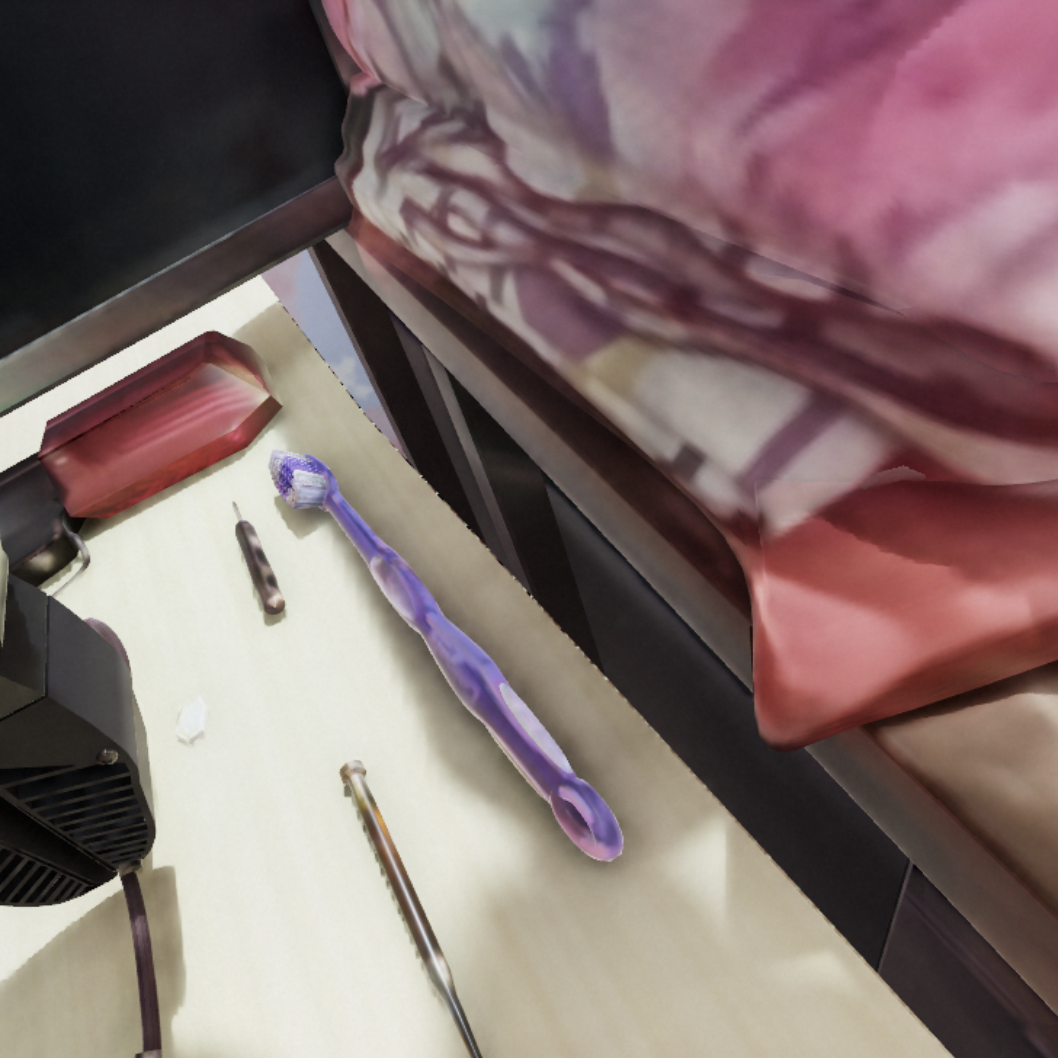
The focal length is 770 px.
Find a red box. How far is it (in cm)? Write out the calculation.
Position in the image: (182, 394)
Opposite edges: (53, 486), (265, 367)
Span in the image = sqrt((265 - 53)^2 + (486 - 367)^2) = 243 px
Physical span: about 10.1 cm
Depth = focal length * physical span / span in the image = 770 * 10.1 / 243 = 32.0 cm
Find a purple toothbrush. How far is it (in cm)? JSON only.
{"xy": [298, 480], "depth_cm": 26.9}
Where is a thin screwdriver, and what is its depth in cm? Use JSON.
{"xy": [372, 818], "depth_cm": 18.9}
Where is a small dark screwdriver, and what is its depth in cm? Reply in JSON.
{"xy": [257, 567], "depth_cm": 26.2}
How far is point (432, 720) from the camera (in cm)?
20.9
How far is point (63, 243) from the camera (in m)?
0.290
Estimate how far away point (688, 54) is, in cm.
13.2
